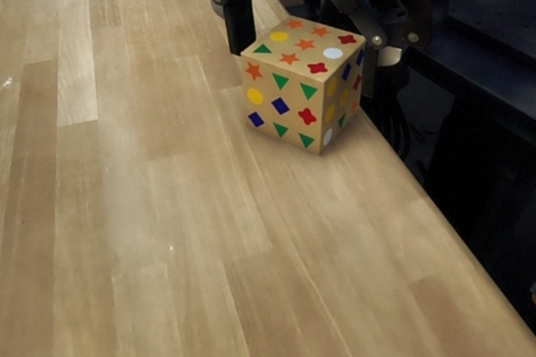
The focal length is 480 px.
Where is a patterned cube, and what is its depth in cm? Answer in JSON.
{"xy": [289, 76], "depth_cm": 27.2}
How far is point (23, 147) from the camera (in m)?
0.31
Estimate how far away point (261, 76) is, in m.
0.28
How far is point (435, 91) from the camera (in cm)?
156.6
